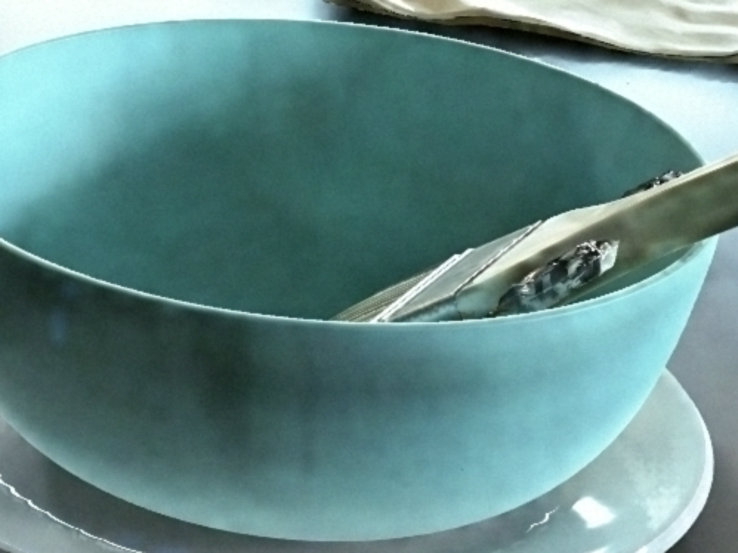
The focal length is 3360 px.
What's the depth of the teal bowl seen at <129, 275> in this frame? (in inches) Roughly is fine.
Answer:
Approx. 30 in.
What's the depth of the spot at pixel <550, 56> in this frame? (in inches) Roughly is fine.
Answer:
Approx. 39 in.
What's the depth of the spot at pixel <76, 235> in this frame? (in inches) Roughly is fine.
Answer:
Approx. 30 in.
